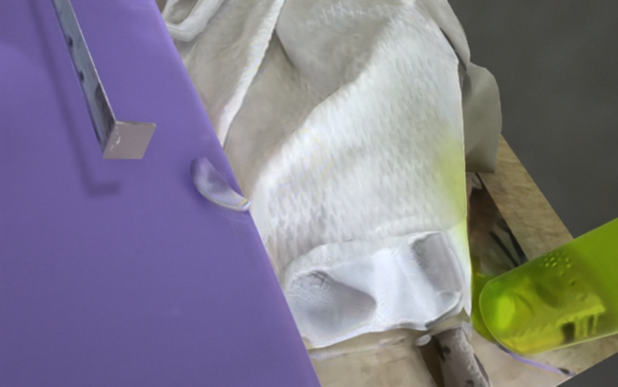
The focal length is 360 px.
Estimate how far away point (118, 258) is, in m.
0.132
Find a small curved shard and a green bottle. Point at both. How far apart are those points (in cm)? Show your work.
Small curved shard: pixel (202, 168), depth ≈ 16.4 cm
Green bottle: pixel (587, 295), depth ≈ 29.9 cm
Offset across the image ≈ 29.9 cm
Depth offset = 29.9 − 16.4 = 13.5 cm
Distance = √(offset across the image² + depth offset²) = √(29.9² + 13.5²) = 32.8 cm
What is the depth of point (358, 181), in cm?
30.1
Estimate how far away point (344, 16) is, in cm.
32.8
